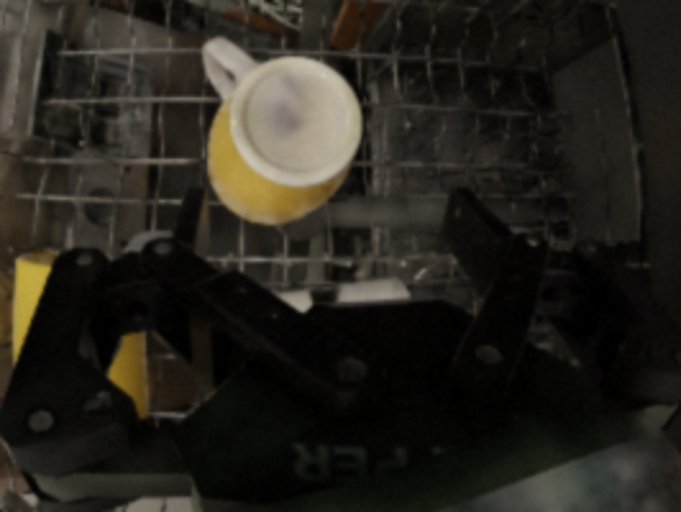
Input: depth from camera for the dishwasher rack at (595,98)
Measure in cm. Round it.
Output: 34
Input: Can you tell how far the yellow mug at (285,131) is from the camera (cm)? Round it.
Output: 21
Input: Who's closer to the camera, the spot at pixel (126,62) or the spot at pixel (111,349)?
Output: spot at pixel (111,349)
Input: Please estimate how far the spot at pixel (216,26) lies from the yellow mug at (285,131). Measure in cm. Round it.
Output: 38
